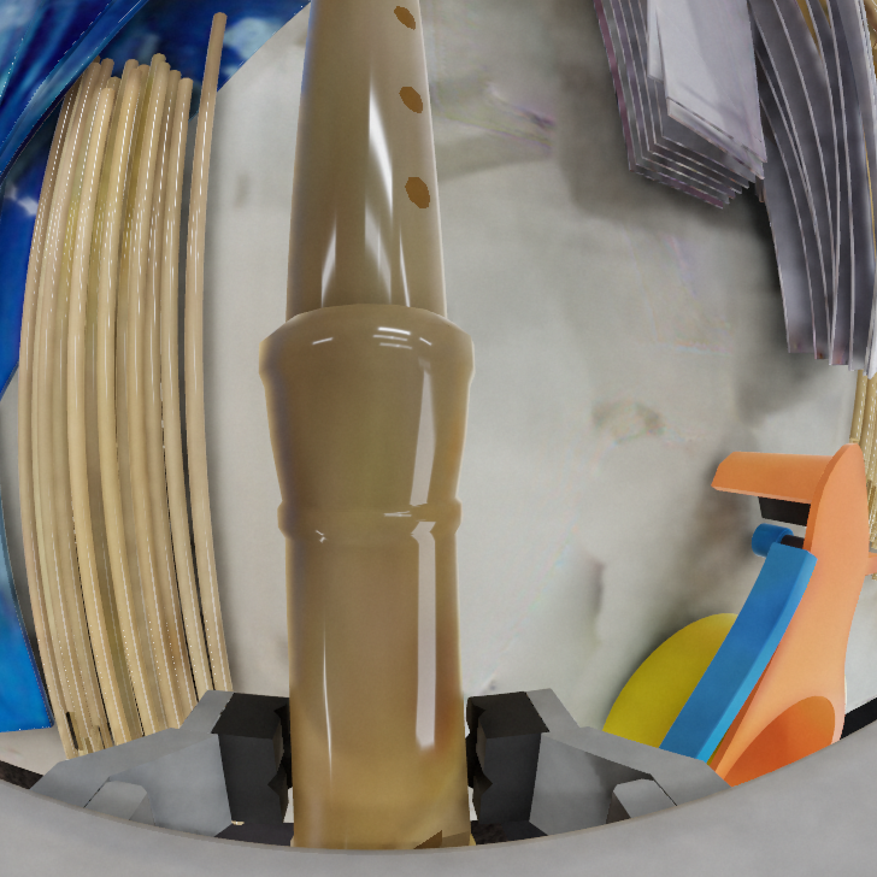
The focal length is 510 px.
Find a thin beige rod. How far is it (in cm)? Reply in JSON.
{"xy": [80, 448], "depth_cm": 14.1}
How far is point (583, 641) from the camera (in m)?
0.164
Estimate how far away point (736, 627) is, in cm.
12.1
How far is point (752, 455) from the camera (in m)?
0.155
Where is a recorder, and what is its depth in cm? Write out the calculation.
Position in the image: (368, 125)
Endpoints: (266, 400), (469, 400)
Apparent size = 469 - 266 = 203 px
True size ≈ 2.6 cm
Distance = focal length × true size / apparent size = 510 × 2.6 / 203 = 6.5 cm
